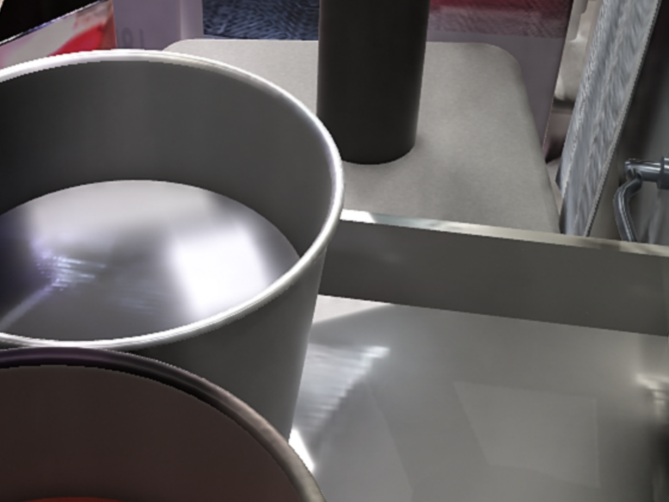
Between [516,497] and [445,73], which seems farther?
[445,73]

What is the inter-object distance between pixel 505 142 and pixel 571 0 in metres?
0.326

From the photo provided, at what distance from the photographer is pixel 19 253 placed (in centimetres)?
49.8

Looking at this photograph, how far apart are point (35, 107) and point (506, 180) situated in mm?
1005

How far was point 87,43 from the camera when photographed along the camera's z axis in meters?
1.557

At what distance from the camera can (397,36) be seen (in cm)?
134.7

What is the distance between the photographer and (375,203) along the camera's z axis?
1.406m

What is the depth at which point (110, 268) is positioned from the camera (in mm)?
493

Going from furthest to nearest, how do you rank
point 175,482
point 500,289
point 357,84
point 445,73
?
point 445,73, point 357,84, point 500,289, point 175,482

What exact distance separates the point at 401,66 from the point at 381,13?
3.13 inches

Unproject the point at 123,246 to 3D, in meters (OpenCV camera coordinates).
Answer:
(-0.091, -0.002, 0.504)

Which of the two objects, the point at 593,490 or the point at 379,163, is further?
the point at 379,163

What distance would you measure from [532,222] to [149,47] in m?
0.784

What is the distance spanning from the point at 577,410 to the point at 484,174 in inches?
35.84

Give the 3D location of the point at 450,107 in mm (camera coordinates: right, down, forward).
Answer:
(154, -190, 1562)

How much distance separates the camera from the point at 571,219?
1.225 meters

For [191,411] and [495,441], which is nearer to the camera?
[191,411]

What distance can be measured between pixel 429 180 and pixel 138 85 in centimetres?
95.5

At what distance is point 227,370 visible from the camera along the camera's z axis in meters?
0.410

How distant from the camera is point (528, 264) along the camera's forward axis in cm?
58.5

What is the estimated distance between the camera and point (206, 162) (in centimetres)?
52.7

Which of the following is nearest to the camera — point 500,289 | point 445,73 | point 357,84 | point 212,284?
point 212,284

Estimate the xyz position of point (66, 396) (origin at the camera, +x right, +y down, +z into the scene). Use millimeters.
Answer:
(-86, 47, 372)
